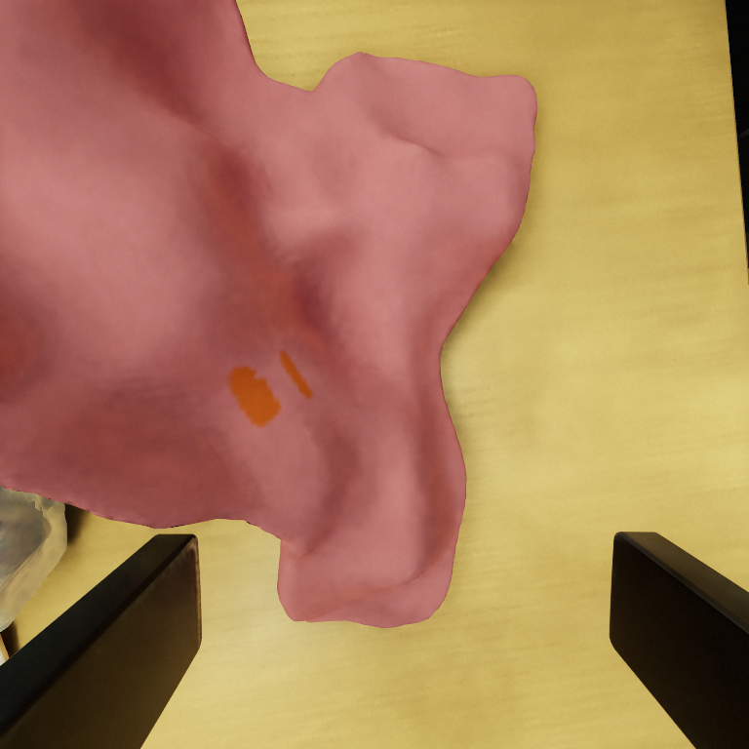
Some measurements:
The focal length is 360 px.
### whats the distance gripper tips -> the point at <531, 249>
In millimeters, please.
The distance separating the point at <531, 249> from the fingertips is 119 millimeters.

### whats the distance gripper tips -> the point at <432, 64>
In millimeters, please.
The distance separating the point at <432, 64> from the fingertips is 157 millimeters.

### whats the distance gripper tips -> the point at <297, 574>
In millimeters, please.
The distance separating the point at <297, 574> from the fingertips is 30 millimeters.

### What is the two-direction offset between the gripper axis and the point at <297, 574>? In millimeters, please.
In the gripper's own frame, pointing the fingers straight at the point at <297, 574> calls for a shift of 24 millimeters left and 12 millimeters down.

